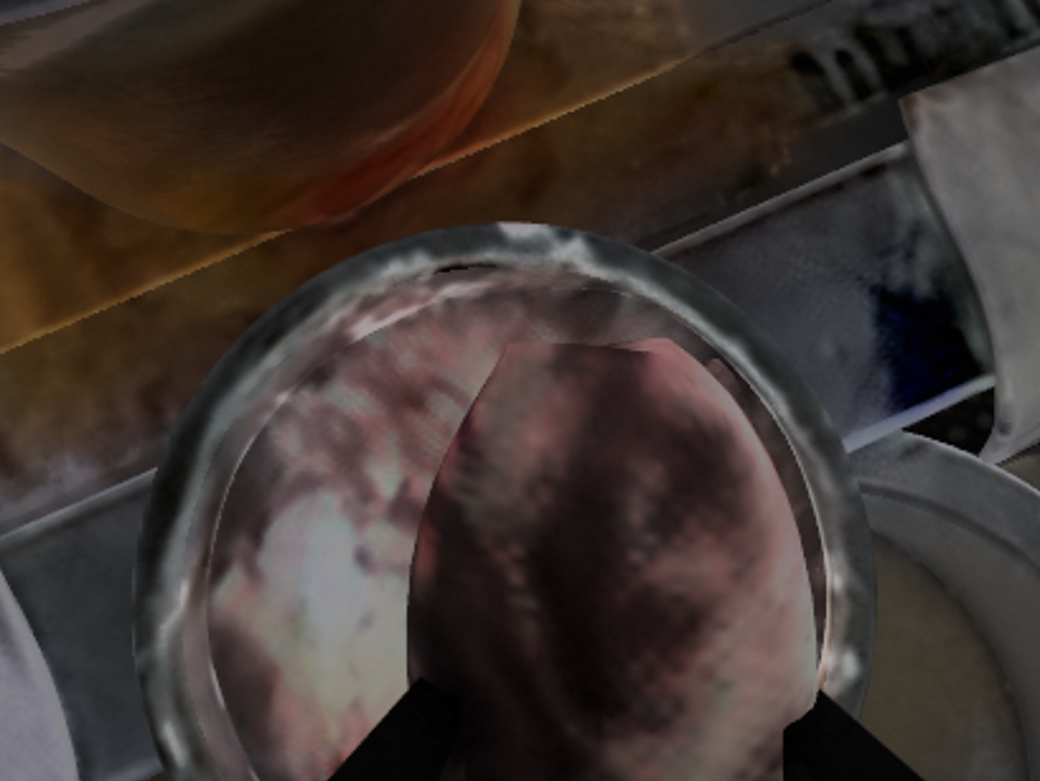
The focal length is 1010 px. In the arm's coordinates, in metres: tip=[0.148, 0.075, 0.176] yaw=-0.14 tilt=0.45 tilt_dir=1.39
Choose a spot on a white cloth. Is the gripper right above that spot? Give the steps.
White cloth: pixel (1026, 186)
Spot straight below the gripper: (562, 576)
Gap right in the picture ≈ 0.136 m
Gap up in the picture ≈ 0.105 m
Picture right, in the arm's axes = (cos(yaw), sin(yaw)) = (cos(-0.14), sin(-0.14)) = (0.990, -0.140)
Picture up, in the arm's axes = (-sin(yaw), cos(yaw)) = (0.140, 0.990)
Move = gap right × picture right + gap up × picture up = 0.136 × (0.990, -0.140) + 0.105 × (0.140, 0.990) = (0.149, 0.085) m
New position = tip + move = (0.148, 0.075) + (0.149, 0.085) = (0.297, 0.160) m
Length of the move = √(0.149² + 0.085²) = 0.172 m
Lined up (within 0.02 m)? 0.172 ≥ 0.02, so no
